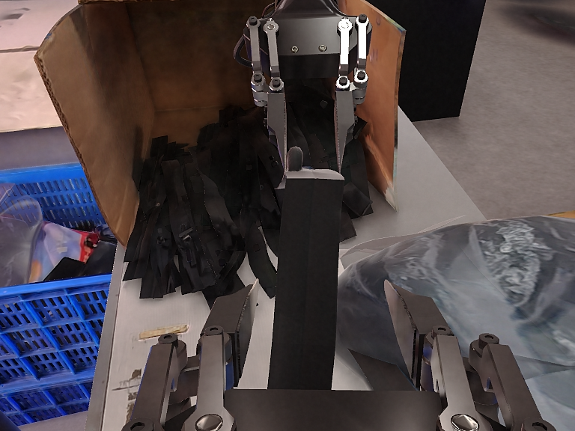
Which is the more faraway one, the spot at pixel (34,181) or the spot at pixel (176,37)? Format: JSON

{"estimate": "spot at pixel (34,181)"}

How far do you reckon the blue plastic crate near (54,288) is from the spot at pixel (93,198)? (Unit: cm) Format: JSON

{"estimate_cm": 41.0}

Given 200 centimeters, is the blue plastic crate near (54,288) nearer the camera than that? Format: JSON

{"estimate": true}

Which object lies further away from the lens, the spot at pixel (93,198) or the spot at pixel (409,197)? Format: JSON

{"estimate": "spot at pixel (93,198)"}

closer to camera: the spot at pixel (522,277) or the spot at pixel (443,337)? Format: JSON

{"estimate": "spot at pixel (443,337)"}

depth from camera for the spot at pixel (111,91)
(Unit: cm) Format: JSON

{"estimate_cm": 73.0}

